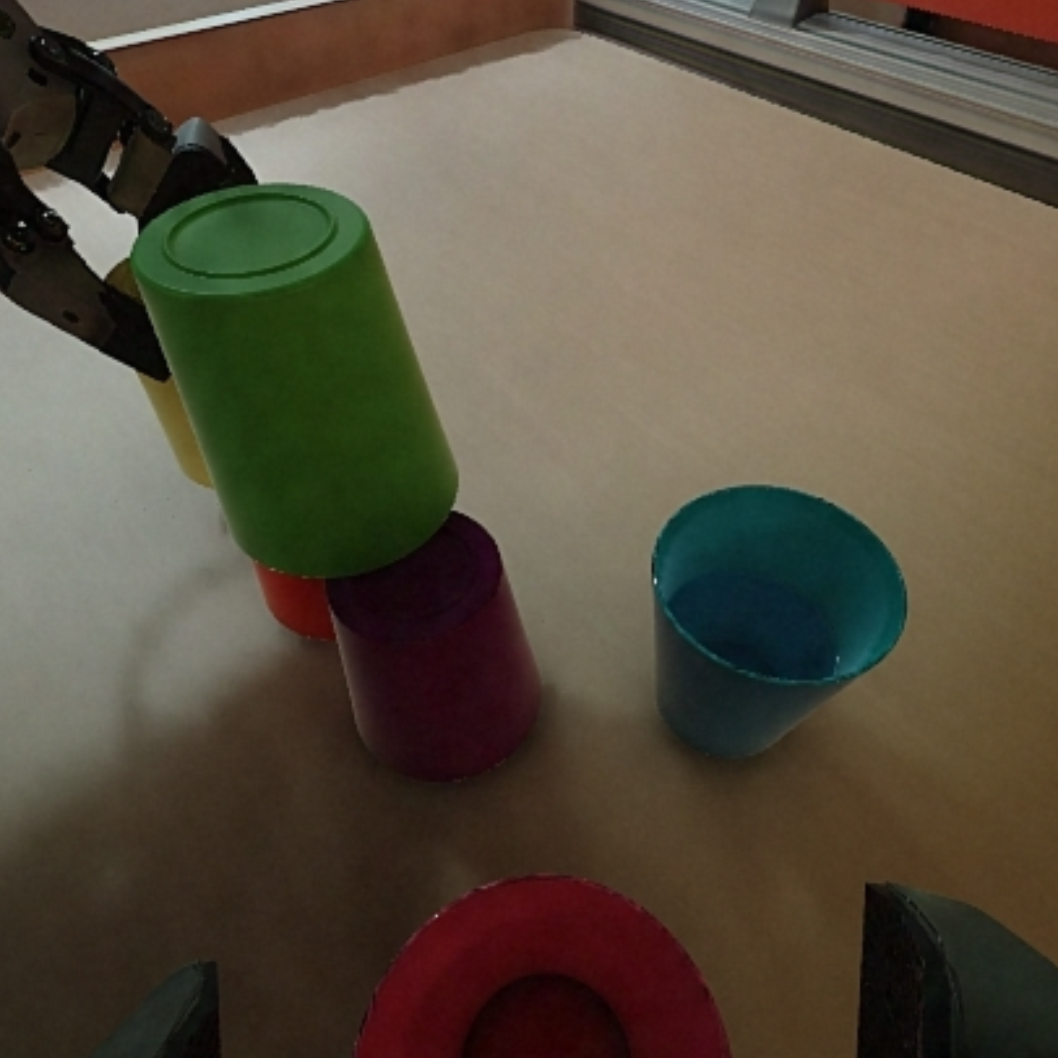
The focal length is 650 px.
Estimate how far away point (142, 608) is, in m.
0.289
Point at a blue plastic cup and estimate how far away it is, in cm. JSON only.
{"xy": [751, 571], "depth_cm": 24.4}
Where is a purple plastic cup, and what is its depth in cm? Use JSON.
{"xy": [397, 642], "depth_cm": 18.3}
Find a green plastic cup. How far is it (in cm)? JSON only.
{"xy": [334, 470], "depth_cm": 16.8}
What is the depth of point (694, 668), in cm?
19.4
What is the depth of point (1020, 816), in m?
0.236
